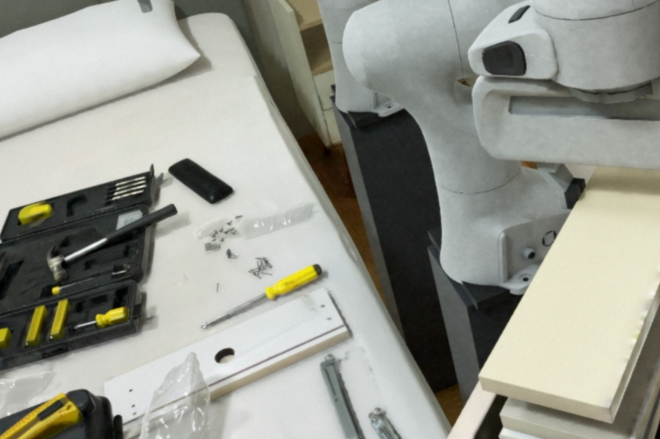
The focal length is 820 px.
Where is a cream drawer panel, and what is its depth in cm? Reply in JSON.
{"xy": [609, 277], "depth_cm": 50.3}
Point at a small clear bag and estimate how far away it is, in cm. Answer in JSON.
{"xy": [285, 218], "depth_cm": 144.3}
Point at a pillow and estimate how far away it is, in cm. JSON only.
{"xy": [0, 84], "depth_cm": 195.4}
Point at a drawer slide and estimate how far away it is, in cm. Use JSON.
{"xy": [344, 410], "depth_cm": 104.9}
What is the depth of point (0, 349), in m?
1.276
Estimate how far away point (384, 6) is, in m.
0.920
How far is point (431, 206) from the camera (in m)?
1.646
